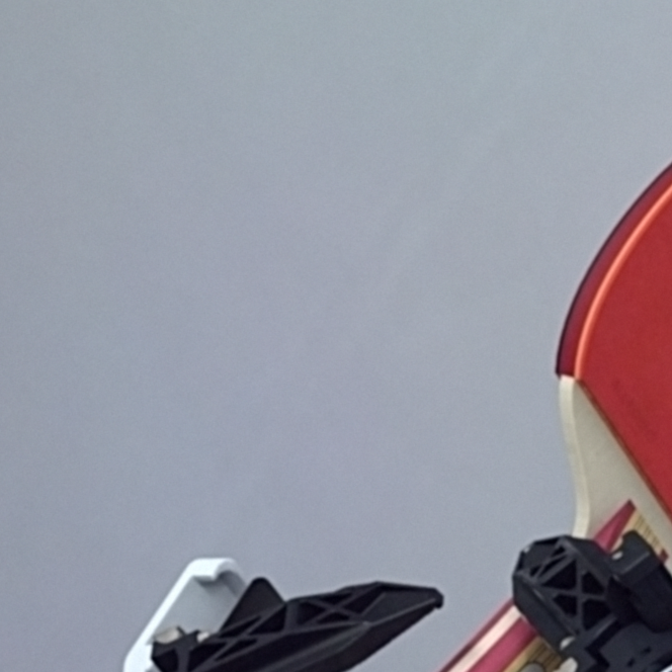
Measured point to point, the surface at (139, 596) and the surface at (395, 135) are 0.36 m apart.
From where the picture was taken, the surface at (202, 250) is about 2.46 m away.
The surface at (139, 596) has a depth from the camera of 2.54 m.
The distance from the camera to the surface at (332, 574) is 2.41 m.
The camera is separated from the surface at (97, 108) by 2.52 m.
